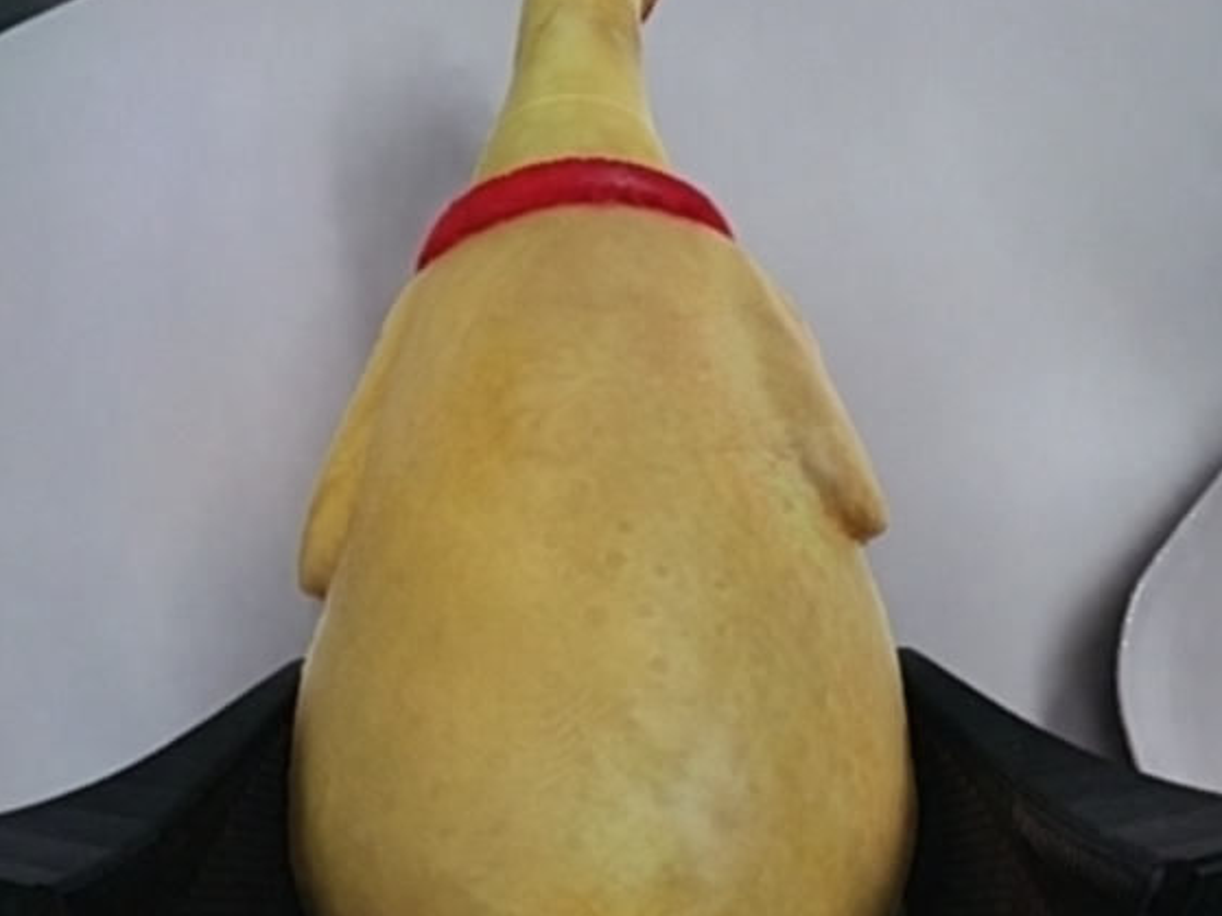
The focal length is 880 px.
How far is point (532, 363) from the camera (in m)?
0.100
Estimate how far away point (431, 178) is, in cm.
27.6
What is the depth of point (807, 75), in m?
0.285
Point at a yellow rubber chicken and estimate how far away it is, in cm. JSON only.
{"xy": [565, 420], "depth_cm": 9.4}
